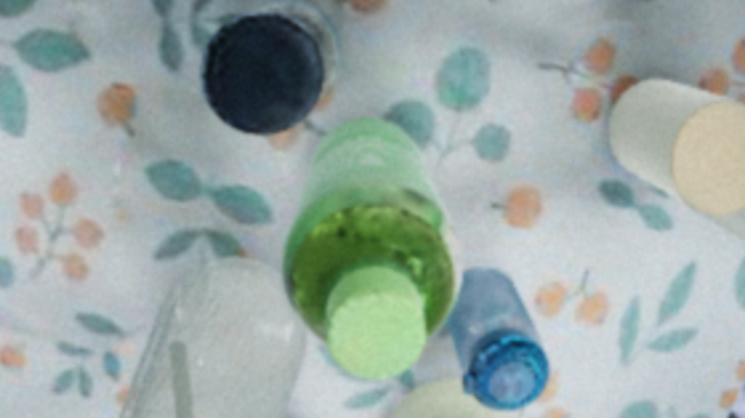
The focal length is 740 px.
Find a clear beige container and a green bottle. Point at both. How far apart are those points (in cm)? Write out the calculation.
Clear beige container: pixel (733, 185), depth ≈ 25.7 cm
Green bottle: pixel (368, 166), depth ≈ 27.0 cm
Offset in the image plane ≈ 14.1 cm
Depth offset = 27.0 - 25.7 = 1.3 cm
Distance = sqrt(offset in the image plane^2 + depth offset^2) = sqrt(14.1^2 + 1.3^2) = 14.2 cm
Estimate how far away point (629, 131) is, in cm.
36.3
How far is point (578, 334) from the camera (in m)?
0.44
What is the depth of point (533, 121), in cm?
39.4
